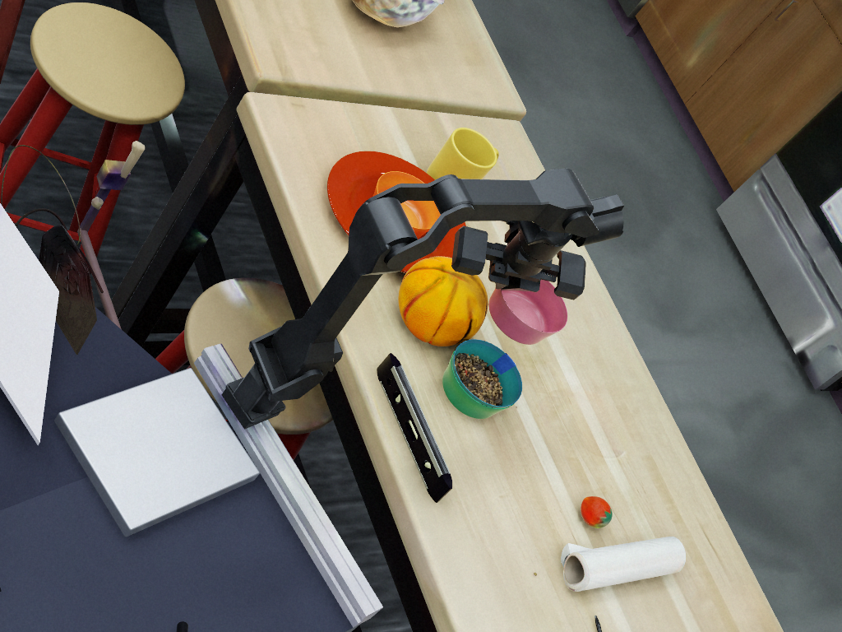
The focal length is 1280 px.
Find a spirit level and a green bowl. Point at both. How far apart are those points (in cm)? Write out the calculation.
Spirit level: pixel (426, 443), depth ≈ 175.8 cm
Green bowl: pixel (512, 392), depth ≈ 191.3 cm
Difference in the image plane ≈ 14.4 cm
Depth difference = 191.3 - 175.8 = 15.5 cm
Total distance = √(difference in the image plane² + depth difference²) = √(14.4² + 15.5²) = 21.2 cm
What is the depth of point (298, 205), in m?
1.98
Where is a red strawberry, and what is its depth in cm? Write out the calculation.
Position in the image: (589, 507)
Edges: (580, 512), (612, 512)
Apparent size = 612 - 580 = 32 px
Real size ≈ 4.7 cm
Depth = focal length × real size / apparent size = 1280 × 4.7 / 32 = 188.0 cm
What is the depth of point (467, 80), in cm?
242.4
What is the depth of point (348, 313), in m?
1.59
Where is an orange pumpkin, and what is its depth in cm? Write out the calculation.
Position in the image: (459, 315)
Edges: (403, 278), (480, 328)
Apparent size = √((480 - 403)² + (328 - 278)²) = 92 px
Real size ≈ 13.7 cm
Depth = focal length × real size / apparent size = 1280 × 13.7 / 92 = 190.6 cm
